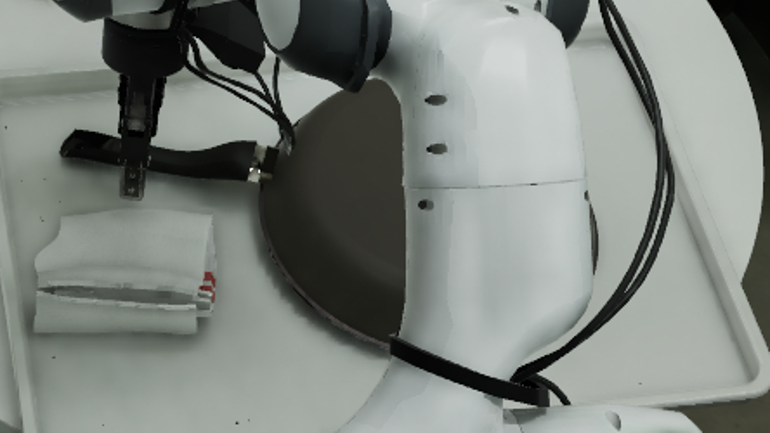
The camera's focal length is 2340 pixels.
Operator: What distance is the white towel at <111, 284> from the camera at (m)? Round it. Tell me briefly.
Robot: 2.0 m from the camera.
